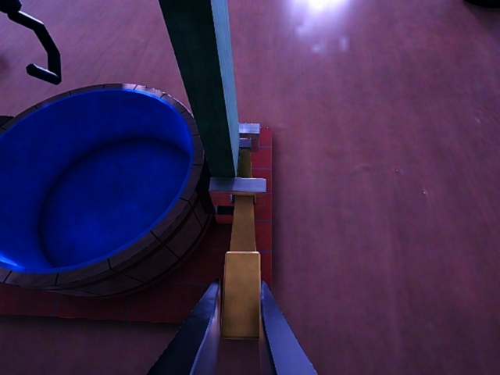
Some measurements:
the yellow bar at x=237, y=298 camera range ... 9.5 cm
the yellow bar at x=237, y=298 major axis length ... 5.9 cm
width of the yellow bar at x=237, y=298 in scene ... 1.5 cm
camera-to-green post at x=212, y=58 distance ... 6.7 cm
